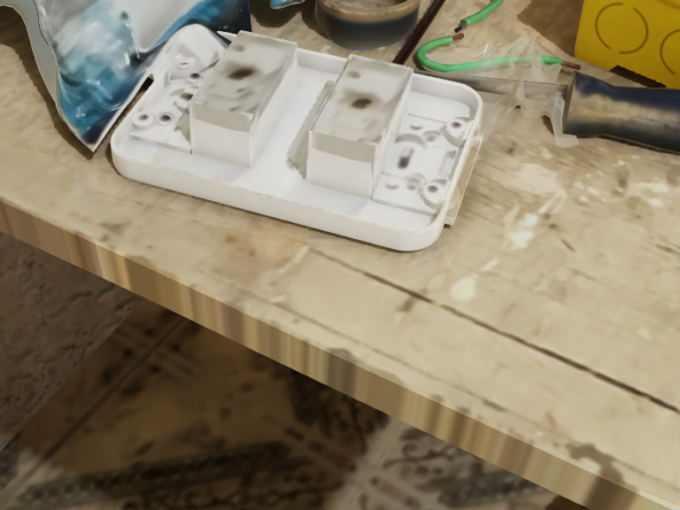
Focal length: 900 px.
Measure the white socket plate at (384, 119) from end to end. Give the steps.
Real size ≈ 12.5 cm
Edges: (146, 90), (470, 176)
Size in pixels = √((470 − 146)² + (176 − 90)²) = 335 px
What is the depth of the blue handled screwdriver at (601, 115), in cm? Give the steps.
Real size ≈ 1.9 cm
Edges: (598, 134), (607, 82)
Size in pixels = √((607 − 598)² + (134 − 82)²) = 53 px
Depth = focal length × real size ÷ size in pixels = 900 × 1.9 ÷ 53 = 32.3 cm
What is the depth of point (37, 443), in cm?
107.8
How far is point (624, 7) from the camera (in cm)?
34.7
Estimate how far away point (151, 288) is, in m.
0.295
